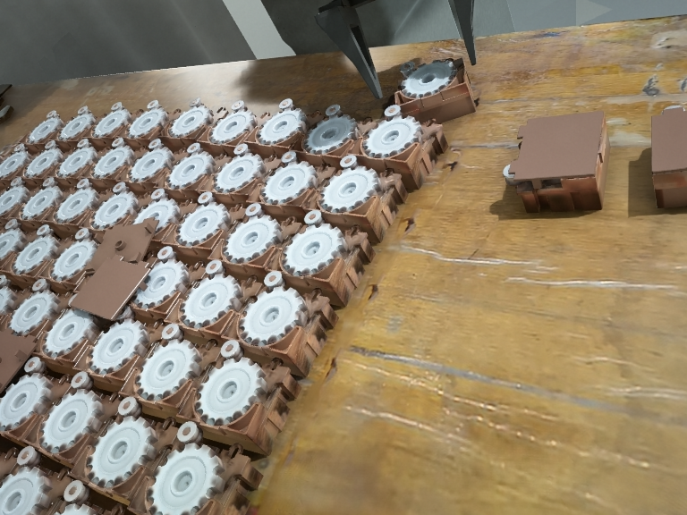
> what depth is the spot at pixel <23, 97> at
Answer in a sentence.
The photo places the spot at pixel <23, 97> at a depth of 981 millimeters.
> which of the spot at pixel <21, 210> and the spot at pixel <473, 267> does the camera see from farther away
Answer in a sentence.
From the camera's viewpoint, the farther of the spot at pixel <21, 210> and the spot at pixel <473, 267> is the spot at pixel <21, 210>.
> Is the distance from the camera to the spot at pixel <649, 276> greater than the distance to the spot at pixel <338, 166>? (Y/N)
N
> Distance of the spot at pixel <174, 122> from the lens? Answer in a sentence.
The spot at pixel <174, 122> appears at a camera distance of 669 millimeters.
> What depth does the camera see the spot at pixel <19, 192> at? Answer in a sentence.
The distance from the camera to the spot at pixel <19, 192> is 712 millimeters.
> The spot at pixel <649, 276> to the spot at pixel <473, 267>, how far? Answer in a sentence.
The Euclidean distance from the spot at pixel <649, 276> to the spot at pixel <473, 267> measures 104 millimeters.
